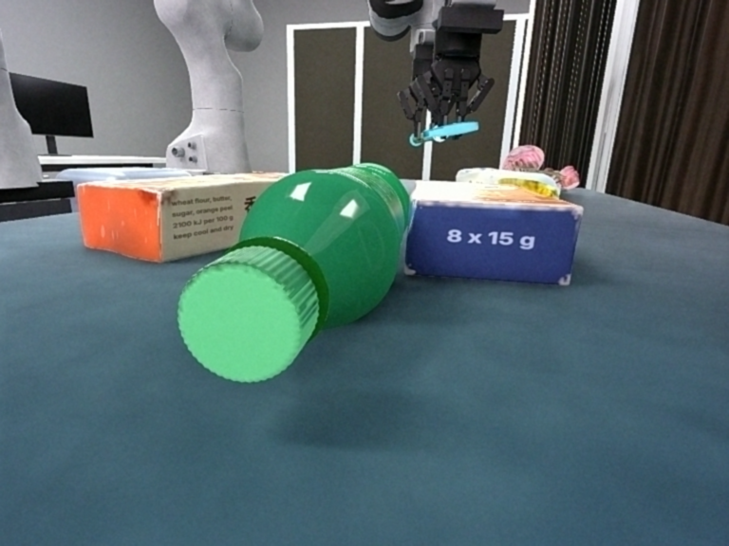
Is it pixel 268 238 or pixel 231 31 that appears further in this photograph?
pixel 231 31

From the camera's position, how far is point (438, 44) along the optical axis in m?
0.66

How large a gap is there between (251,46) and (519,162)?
2.198 feet

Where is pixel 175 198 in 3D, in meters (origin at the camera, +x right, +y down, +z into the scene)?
(-0.116, -0.046, 0.254)

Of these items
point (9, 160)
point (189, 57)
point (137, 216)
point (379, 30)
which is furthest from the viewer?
point (379, 30)

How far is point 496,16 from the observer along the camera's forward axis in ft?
1.94

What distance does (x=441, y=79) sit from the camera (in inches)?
26.47

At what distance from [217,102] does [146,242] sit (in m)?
0.75

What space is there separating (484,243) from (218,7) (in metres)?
0.88

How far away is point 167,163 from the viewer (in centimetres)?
96.9

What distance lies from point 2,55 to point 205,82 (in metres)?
0.41

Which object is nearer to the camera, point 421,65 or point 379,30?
point 421,65

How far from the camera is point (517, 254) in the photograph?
0.23 m

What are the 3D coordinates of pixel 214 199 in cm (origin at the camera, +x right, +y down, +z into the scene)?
(-10.2, -5.0, 28.1)

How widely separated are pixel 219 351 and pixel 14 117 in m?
0.63

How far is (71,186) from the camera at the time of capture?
1.920 ft

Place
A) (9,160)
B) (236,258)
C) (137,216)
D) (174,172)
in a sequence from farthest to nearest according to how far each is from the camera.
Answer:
(174,172)
(9,160)
(137,216)
(236,258)

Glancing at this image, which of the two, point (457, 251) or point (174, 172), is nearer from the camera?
point (457, 251)

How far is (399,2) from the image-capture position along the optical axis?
2.650 feet

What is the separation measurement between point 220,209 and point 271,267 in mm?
219

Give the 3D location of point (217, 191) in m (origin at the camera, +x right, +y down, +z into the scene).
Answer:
(-0.100, -0.056, 0.283)

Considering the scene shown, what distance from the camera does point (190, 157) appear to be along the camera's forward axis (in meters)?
0.92

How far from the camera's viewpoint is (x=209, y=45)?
0.85 meters
